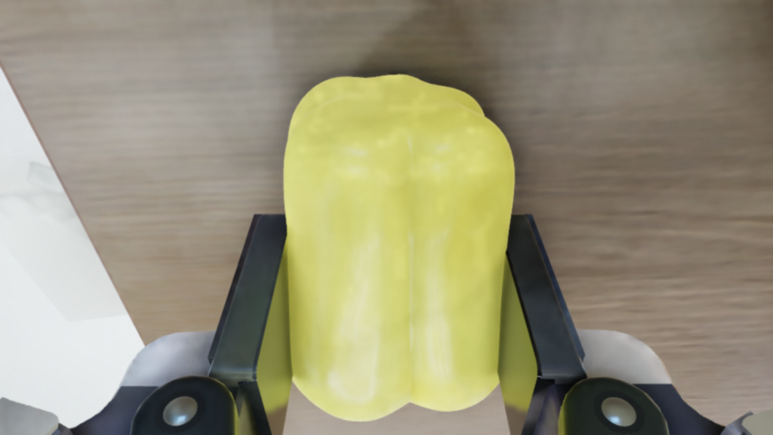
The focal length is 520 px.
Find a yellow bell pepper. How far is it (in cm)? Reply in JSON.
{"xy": [404, 158], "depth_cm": 7.7}
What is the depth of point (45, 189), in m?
0.981
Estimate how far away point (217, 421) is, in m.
0.061
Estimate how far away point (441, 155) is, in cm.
7.5
